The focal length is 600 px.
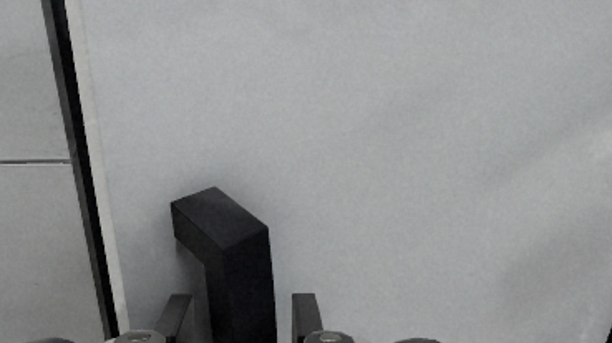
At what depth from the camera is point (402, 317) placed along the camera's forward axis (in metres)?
0.269

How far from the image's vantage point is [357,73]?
187 mm

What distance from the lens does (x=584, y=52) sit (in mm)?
259

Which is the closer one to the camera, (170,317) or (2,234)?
(170,317)

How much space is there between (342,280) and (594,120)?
15.0 cm

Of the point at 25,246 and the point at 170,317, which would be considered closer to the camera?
the point at 170,317

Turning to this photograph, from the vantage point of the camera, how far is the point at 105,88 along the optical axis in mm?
141

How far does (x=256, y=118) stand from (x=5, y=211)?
0.827 feet

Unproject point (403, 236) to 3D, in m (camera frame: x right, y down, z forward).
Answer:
(0.038, 0.025, 0.242)

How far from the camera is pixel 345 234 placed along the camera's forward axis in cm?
22.0

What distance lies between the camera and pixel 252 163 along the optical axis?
0.588 ft

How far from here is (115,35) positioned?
13.7cm

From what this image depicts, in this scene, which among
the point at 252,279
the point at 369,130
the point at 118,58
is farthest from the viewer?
the point at 369,130

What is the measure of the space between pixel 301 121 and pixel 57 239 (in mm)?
249

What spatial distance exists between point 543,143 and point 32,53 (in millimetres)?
254

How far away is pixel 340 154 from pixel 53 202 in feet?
0.745

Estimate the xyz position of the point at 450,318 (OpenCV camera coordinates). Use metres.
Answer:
(0.068, 0.070, 0.296)

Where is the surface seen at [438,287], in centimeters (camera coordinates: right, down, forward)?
(5.9, 5.1, 27.6)

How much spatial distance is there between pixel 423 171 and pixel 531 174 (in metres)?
0.075

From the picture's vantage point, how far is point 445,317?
0.958 ft

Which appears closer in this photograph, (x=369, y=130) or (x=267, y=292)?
(x=267, y=292)

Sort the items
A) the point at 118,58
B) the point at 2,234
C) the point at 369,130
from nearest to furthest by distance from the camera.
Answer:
the point at 118,58
the point at 369,130
the point at 2,234

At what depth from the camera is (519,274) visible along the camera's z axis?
0.318 meters
